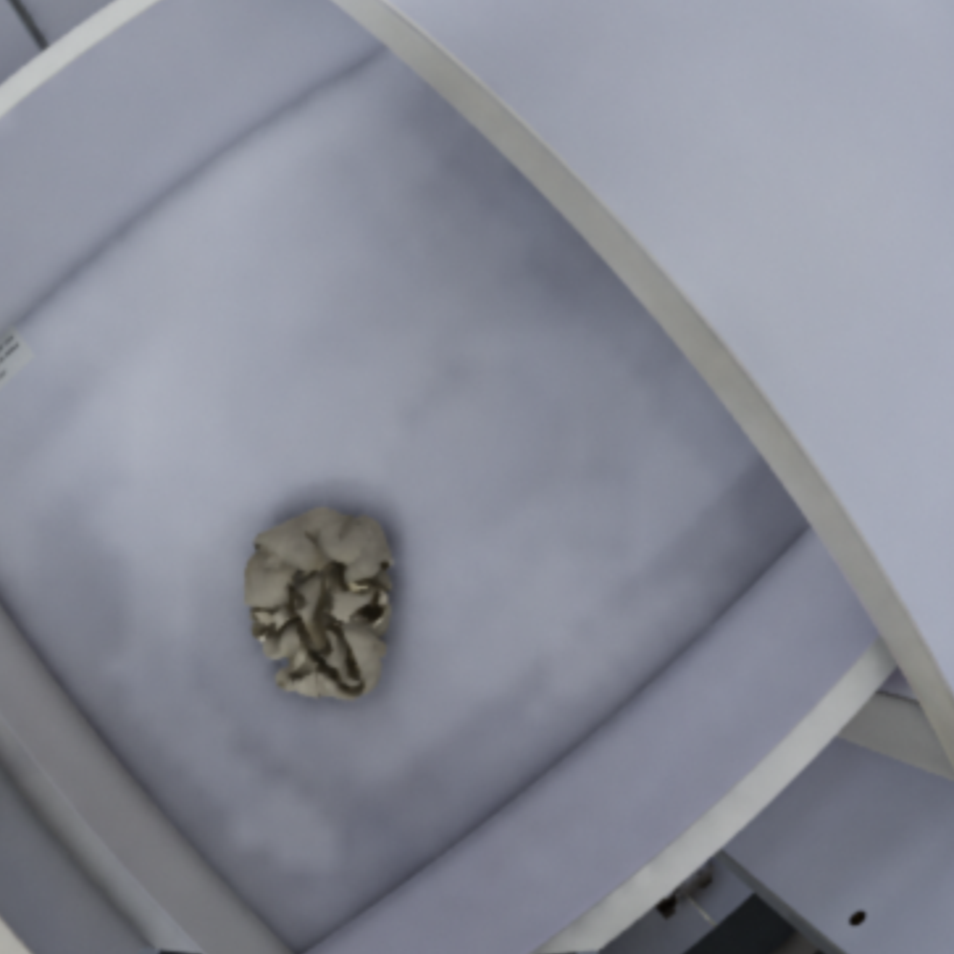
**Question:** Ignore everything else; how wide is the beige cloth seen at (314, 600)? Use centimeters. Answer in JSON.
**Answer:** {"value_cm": 6.6}

